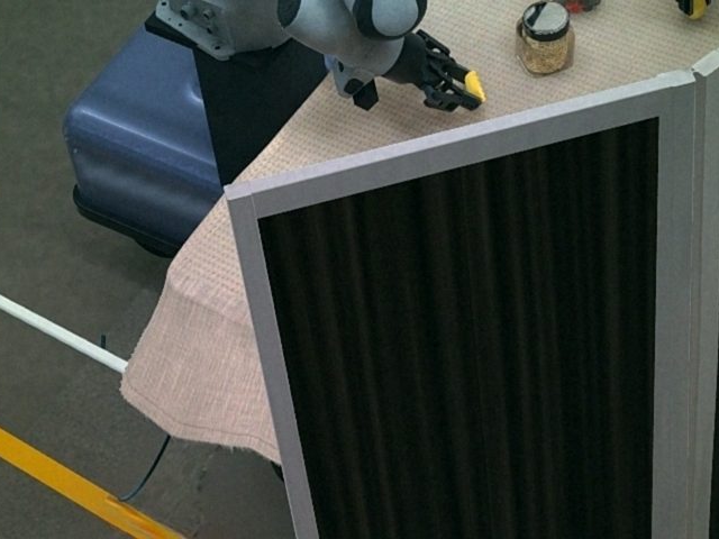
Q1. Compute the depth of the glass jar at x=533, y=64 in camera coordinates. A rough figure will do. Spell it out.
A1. Three hundred thirty-eight centimetres.

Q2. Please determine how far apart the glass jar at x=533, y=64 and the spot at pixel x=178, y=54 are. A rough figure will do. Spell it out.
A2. Eighty-five centimetres.

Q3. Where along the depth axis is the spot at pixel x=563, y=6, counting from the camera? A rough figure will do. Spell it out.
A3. Three hundred thirty-eight centimetres.

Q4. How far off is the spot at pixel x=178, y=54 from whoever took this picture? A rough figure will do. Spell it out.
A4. Four hundred one centimetres.

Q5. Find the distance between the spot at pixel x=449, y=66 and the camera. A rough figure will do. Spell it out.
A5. Three hundred thirty-five centimetres.

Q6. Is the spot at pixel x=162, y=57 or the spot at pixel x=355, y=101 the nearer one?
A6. The spot at pixel x=355, y=101.

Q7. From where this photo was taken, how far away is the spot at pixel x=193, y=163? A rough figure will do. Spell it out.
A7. Three hundred eighty-five centimetres.

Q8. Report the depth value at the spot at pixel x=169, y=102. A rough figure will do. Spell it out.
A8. Three hundred ninety-four centimetres.

